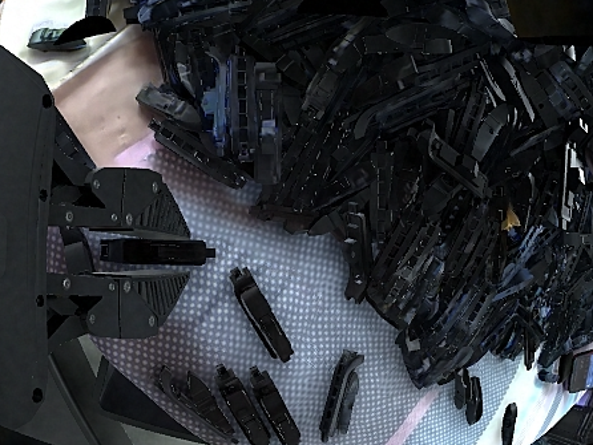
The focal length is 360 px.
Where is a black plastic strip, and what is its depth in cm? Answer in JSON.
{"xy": [249, 283], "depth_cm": 24.0}
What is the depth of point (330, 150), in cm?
23.2
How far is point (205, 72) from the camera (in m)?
0.213
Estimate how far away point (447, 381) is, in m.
0.299
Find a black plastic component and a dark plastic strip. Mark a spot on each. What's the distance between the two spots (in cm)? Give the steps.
Black plastic component: pixel (281, 348), depth ≈ 23.5 cm
Dark plastic strip: pixel (335, 387), depth ≈ 25.8 cm
Gap in the image plane ≈ 5.6 cm
Depth gap = 25.8 - 23.5 = 2.3 cm
Straight-line distance = √(gap in the image plane² + depth gap²) = √(5.6² + 2.3²) = 6.1 cm
